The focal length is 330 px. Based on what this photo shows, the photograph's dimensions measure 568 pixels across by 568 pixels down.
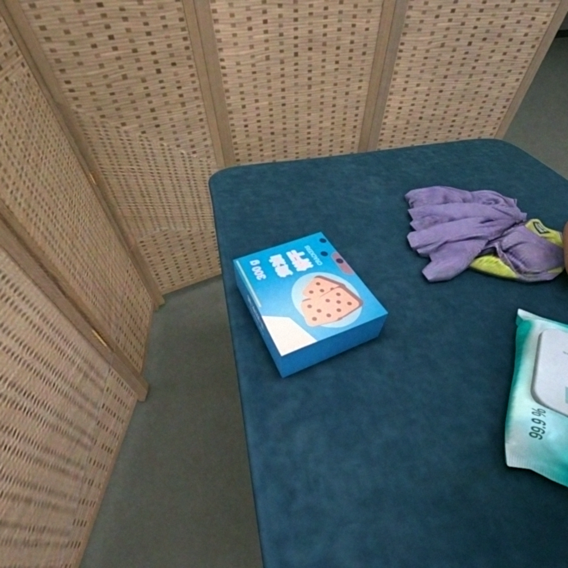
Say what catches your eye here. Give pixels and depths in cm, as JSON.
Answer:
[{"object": "blue box", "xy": [324, 305], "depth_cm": 39.1}, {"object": "purple cloth", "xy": [451, 223], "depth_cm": 51.4}]

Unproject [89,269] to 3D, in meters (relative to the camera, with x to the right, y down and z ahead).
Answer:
(-0.497, -0.038, 0.832)

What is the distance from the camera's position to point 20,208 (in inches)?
23.78

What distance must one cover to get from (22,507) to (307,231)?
743 mm

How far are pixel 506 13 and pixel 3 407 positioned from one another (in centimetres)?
151.8

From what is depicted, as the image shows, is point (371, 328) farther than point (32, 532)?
No

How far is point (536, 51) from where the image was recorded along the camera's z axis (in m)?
0.991

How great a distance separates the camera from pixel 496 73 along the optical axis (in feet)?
3.370

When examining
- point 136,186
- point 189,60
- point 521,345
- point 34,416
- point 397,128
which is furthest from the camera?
point 397,128

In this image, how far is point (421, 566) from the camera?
0.275 meters

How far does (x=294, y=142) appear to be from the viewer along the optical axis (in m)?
1.084

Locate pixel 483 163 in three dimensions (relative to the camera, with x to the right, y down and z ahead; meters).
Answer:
(0.434, -0.262, 0.706)

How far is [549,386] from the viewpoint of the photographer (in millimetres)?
333

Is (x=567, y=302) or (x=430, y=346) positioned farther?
(x=567, y=302)

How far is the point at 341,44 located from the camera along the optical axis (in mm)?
909

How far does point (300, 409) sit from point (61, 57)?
0.885 m

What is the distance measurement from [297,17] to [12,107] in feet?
2.254

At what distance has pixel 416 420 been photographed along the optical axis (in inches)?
13.91
